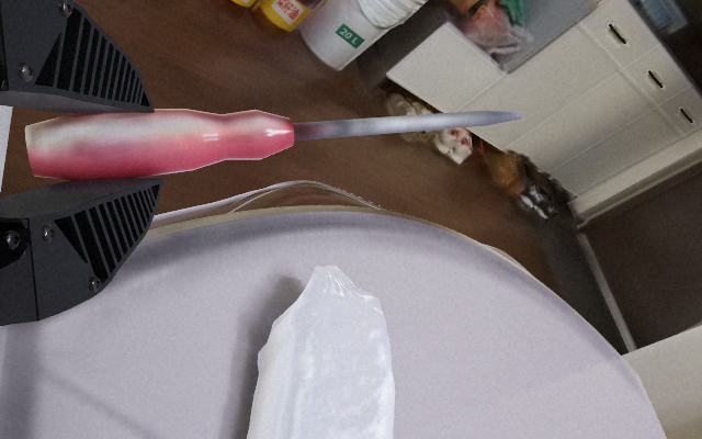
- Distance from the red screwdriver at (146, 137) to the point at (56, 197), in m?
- About 0.033 m, straight-line.
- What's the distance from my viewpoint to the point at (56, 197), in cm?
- Somewhere near 14.8 cm.
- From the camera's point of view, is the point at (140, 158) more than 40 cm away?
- no
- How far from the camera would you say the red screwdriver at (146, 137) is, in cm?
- 17.1 cm.
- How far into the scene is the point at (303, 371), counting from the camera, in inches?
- Estimated at 10.9 in.
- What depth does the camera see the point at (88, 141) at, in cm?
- Maybe 16.6 cm.
